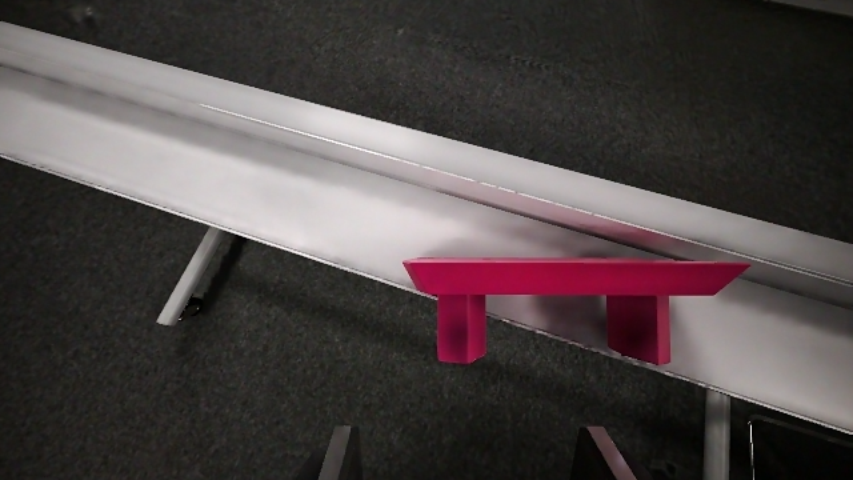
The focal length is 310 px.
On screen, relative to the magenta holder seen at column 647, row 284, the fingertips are lower.
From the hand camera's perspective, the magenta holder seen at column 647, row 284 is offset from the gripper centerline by 3.5 centimeters up.
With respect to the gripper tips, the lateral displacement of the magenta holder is 8.3 centimeters right.
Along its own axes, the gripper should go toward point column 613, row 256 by 10.6 centimeters right and 2.7 centimeters up.
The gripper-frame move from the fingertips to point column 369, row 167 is 5.2 centimeters left, 8.1 centimeters up and 13.9 centimeters forward.
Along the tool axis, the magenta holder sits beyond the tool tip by 4.4 centimeters.
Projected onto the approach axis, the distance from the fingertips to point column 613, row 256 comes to 10.5 centimeters.
